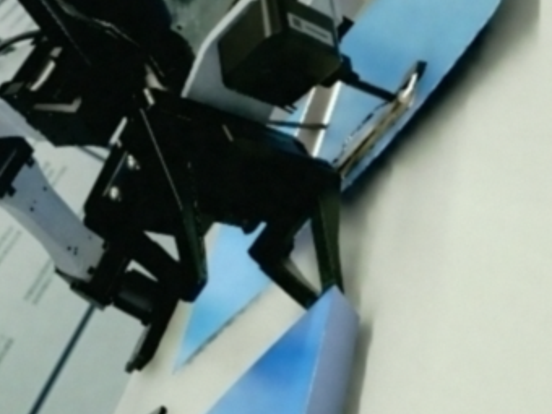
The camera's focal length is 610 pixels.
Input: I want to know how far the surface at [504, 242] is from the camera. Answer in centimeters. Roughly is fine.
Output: 20
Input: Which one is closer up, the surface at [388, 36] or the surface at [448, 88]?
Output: surface at [448, 88]
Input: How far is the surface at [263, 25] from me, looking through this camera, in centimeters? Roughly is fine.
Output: 26
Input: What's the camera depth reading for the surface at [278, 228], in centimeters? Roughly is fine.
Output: 33
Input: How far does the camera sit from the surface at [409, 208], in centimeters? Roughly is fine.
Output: 28
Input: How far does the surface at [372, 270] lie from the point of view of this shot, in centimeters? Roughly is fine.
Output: 28
